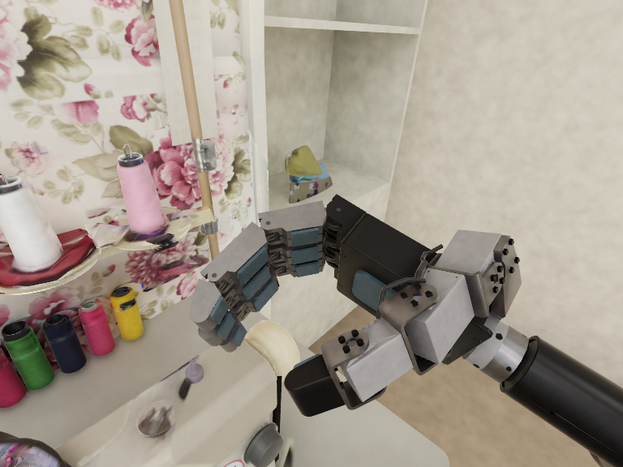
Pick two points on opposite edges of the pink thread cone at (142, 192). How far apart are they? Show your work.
Actual span ≈ 4.4 cm
Edge pixels: (124, 198), (155, 188)
Span in the image = sqrt((155 - 124)^2 + (198 - 188)^2) = 33 px
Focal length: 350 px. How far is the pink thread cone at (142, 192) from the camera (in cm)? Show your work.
Distance = focal length * actual span / span in the image = 350 * 4.4 / 33 = 46.7 cm
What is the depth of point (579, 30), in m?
1.225
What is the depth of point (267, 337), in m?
0.414
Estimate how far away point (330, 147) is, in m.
1.744
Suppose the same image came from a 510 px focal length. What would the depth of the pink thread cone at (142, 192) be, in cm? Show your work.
Distance = focal length * actual span / span in the image = 510 * 4.4 / 33 = 68.0 cm
